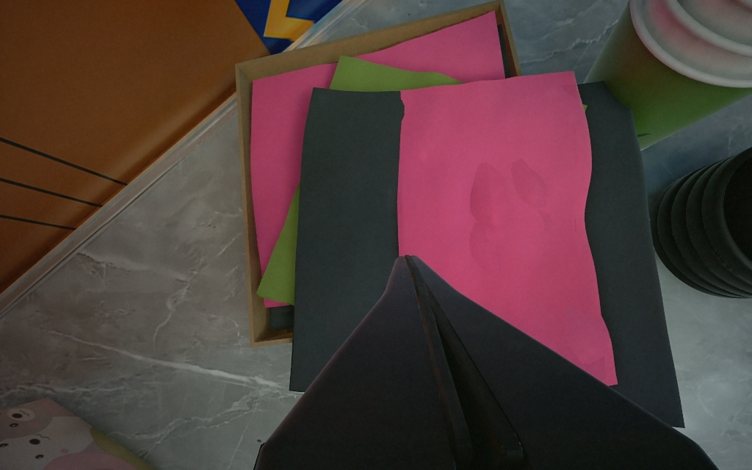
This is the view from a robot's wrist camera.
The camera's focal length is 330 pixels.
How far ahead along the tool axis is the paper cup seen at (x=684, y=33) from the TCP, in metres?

0.079 metres

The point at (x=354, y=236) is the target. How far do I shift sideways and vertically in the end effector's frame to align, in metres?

0.024 metres to the left, 0.037 metres down

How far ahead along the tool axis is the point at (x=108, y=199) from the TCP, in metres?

0.229 metres

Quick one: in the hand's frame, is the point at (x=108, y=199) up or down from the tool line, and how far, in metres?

0.079 metres down

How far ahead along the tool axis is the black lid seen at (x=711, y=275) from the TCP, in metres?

0.072 metres

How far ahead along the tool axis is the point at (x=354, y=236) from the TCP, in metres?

0.085 metres

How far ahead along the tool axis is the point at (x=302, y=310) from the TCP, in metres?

0.061 metres

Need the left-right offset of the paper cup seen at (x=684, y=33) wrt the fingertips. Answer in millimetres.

122 millimetres to the right

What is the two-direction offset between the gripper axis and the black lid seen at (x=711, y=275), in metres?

0.194 metres to the right, 0.057 metres down

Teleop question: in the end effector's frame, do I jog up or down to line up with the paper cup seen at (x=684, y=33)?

up

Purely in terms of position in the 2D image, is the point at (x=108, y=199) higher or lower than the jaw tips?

higher

